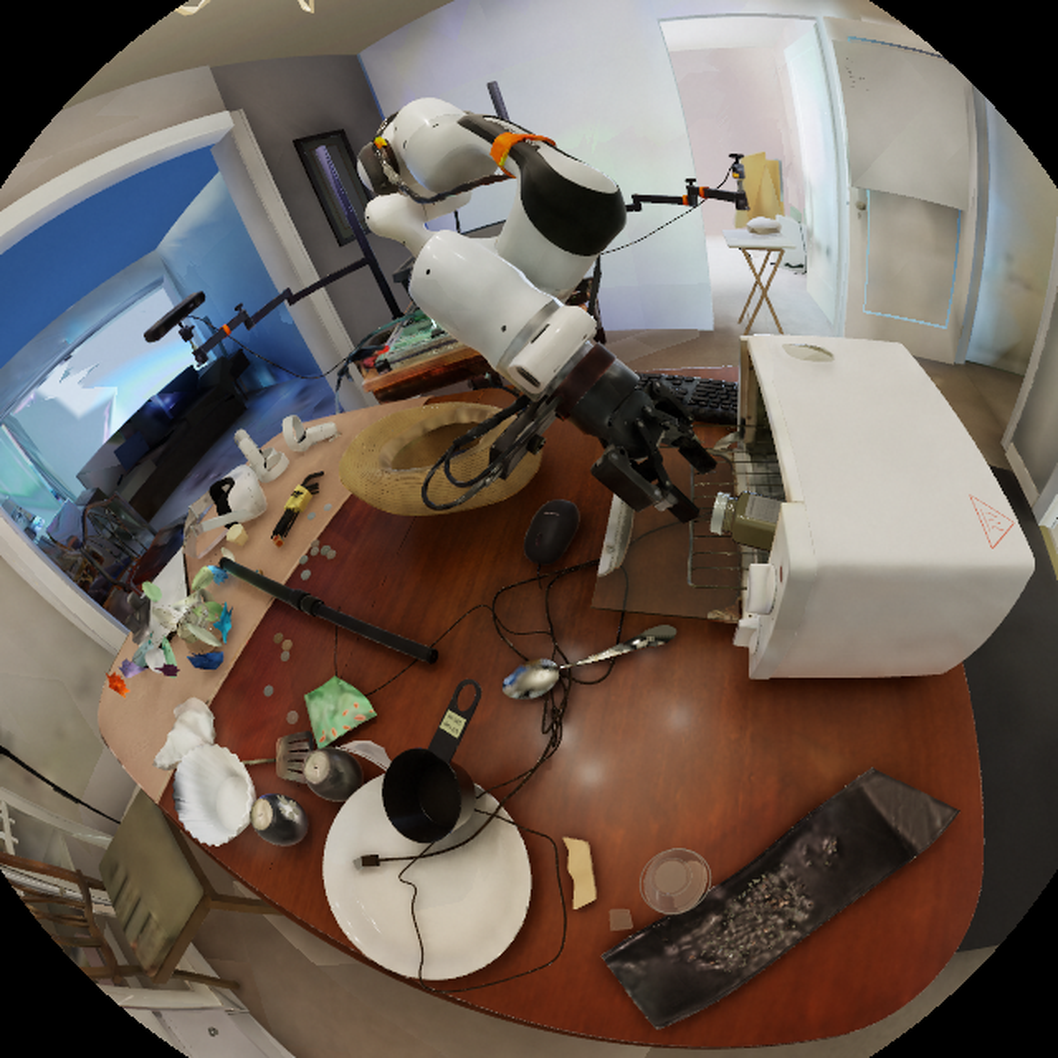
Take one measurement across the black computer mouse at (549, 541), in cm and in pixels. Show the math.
Actual size ≈ 5.5 cm
Edge pixels: (528, 529), (565, 550)
Size in the image = sqrt((565 - 528)^2 + (550 - 529)^2) = 43 px
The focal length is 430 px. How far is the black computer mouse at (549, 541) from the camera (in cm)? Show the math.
Depth = focal length * actual size / size in the image = 430 * 5.5 / 43 = 55.0 cm
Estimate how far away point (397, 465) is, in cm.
71.4
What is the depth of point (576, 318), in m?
0.283
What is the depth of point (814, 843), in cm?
24.6
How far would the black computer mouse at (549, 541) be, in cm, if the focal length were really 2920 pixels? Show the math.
Depth = focal length * actual size / size in the image = 2920 * 5.5 / 43 = 373.5 cm
